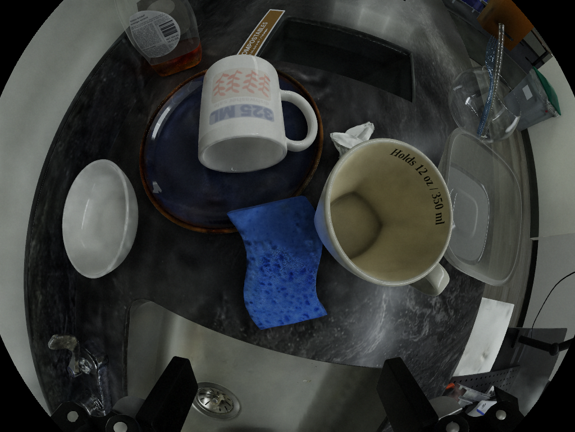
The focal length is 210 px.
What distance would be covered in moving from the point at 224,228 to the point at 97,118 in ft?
0.814

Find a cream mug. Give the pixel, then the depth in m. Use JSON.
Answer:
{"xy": [379, 183], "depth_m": 0.180}

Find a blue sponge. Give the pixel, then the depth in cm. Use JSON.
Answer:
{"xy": [267, 298], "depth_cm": 18.2}

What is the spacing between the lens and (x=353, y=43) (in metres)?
0.305

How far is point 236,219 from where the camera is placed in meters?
0.172

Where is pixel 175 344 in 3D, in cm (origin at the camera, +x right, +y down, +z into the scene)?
(-21.8, 25.0, 32.6)

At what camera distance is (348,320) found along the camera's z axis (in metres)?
0.209

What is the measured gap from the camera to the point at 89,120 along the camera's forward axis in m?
0.176

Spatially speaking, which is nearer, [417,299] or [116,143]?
[417,299]

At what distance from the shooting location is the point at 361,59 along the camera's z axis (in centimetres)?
34.1

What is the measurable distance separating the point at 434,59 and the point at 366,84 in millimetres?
212

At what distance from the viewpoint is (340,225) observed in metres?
0.216

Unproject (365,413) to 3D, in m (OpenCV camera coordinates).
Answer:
(0.140, 0.355, 0.252)

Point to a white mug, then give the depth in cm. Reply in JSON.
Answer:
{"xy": [234, 97], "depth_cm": 14.9}

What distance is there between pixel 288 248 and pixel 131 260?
202mm

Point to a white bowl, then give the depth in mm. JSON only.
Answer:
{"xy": [87, 233], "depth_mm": 202}

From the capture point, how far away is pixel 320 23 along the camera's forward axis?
11.09 inches

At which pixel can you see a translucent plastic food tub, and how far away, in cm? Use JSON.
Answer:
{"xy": [482, 222], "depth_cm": 22.4}

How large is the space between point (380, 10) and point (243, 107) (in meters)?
0.474

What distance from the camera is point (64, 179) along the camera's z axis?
166 mm

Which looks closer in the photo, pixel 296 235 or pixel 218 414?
pixel 296 235
